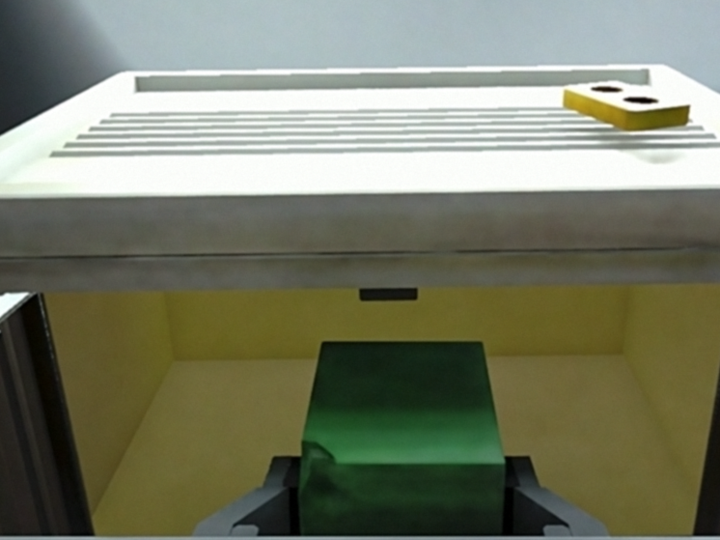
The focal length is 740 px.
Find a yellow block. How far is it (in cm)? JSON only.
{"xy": [639, 101], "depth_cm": 26.6}
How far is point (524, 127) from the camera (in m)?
0.283
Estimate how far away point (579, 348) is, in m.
0.416
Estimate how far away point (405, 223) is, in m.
0.200
